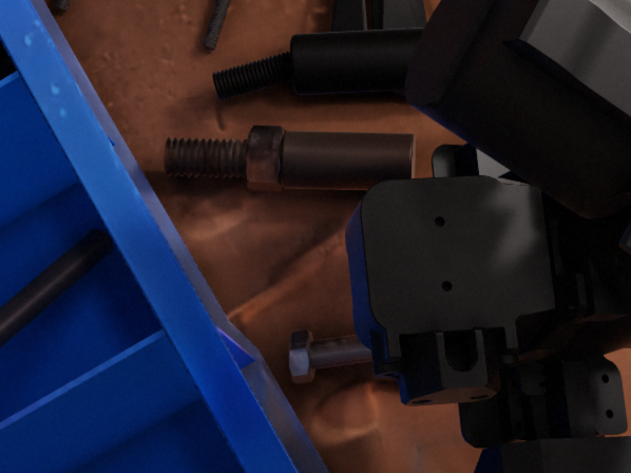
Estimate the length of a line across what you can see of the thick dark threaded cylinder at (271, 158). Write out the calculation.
Actual size ≈ 9.8 cm
Opposite edges: (163, 158), (415, 158)
Size in pixels = 415 - 163 = 252 px
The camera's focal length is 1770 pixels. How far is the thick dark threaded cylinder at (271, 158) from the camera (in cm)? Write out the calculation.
Depth = focal length × actual size / size in pixels = 1770 × 9.8 / 252 = 68.8 cm
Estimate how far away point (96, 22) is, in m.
0.726
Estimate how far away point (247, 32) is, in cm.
72.0
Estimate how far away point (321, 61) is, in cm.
69.0
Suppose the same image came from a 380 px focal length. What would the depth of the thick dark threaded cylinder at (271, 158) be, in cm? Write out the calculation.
Depth = focal length × actual size / size in pixels = 380 × 9.8 / 252 = 14.8 cm
